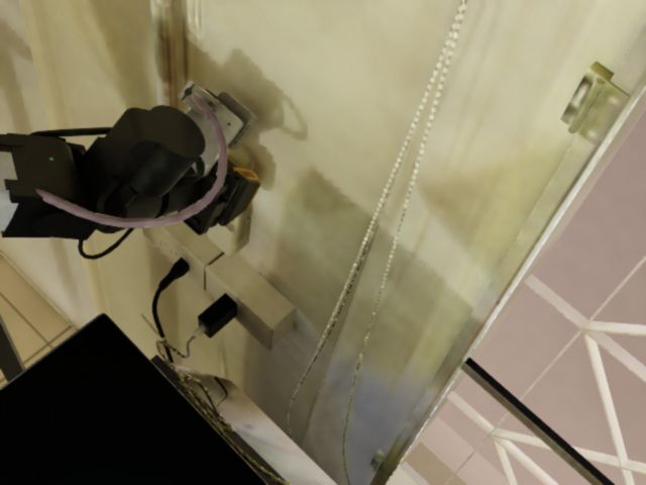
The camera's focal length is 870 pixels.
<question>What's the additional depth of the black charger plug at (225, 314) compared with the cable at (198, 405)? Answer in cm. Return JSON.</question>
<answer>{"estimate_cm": 40.6}</answer>
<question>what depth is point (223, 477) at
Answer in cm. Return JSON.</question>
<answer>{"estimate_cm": 62.3}</answer>
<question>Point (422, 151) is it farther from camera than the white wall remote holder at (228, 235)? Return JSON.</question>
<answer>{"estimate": false}</answer>
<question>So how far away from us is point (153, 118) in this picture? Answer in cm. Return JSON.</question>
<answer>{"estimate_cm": 73.3}</answer>
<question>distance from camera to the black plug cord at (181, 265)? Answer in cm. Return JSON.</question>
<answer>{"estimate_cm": 114.2}</answer>
